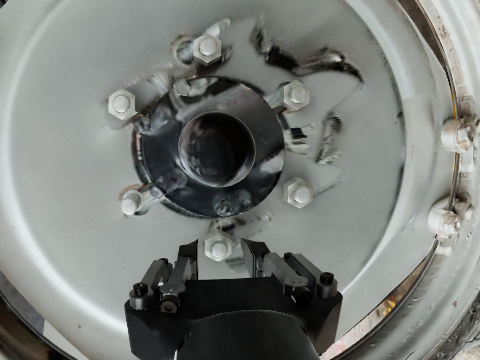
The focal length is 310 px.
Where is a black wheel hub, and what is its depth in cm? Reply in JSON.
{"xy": [213, 163], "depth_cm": 17.1}
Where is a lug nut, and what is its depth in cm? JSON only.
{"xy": [217, 236], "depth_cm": 22.0}
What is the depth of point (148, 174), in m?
0.22
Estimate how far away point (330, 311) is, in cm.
10.7
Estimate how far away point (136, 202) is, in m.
0.21
